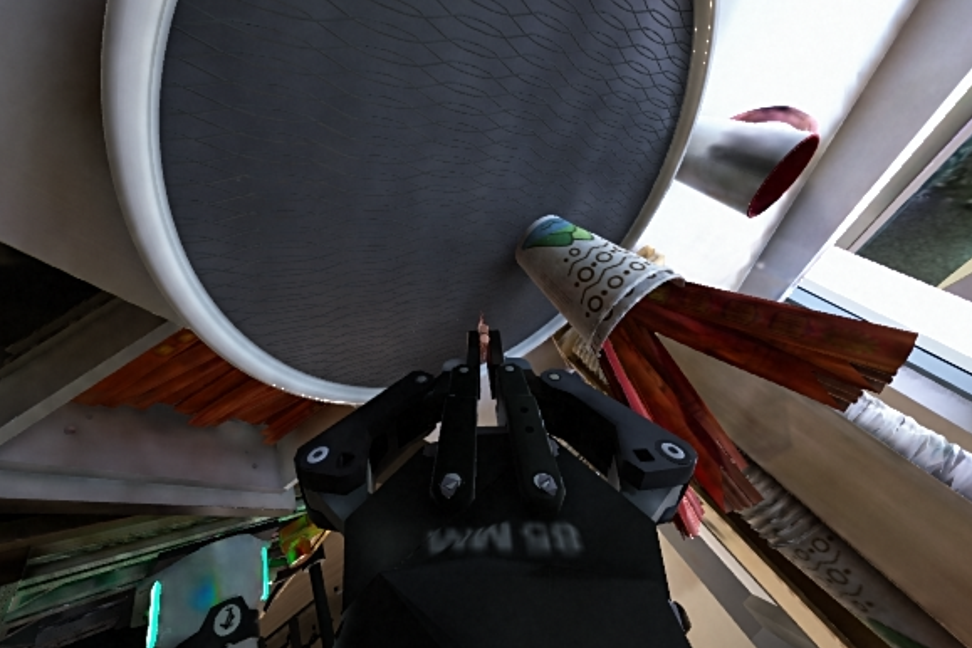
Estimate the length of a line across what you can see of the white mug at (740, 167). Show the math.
Physical size ≈ 12.4 cm
Edge pixels: (722, 204), (771, 106)
Size in pixels = √((771 − 722)² + (204 − 106)²) = 110 px
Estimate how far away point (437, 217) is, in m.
0.234
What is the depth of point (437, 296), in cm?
28.7
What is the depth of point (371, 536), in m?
0.081
